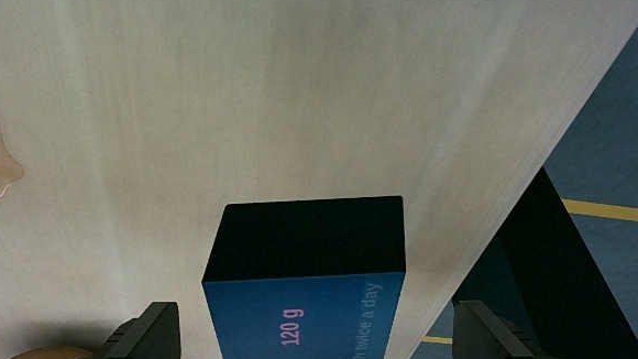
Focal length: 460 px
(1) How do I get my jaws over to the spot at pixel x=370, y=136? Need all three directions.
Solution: right 30mm; up 56mm; forward 106mm
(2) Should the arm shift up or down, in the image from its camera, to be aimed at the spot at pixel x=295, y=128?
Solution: up
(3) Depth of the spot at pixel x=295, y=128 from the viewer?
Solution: 240mm
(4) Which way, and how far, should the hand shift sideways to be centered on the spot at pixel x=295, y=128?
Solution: left 9mm
